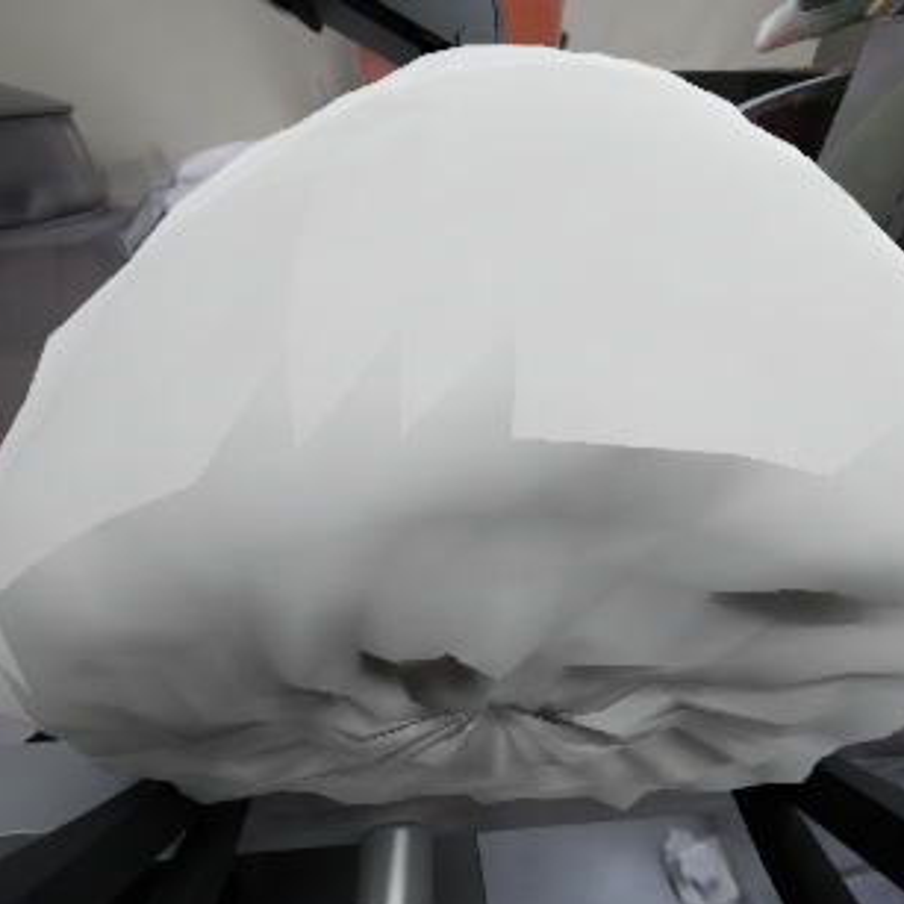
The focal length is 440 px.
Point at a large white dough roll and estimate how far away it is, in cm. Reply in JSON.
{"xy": [634, 490], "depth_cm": 3.1}
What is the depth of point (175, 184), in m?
0.801
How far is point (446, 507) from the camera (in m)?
0.032
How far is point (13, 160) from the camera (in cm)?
78.6
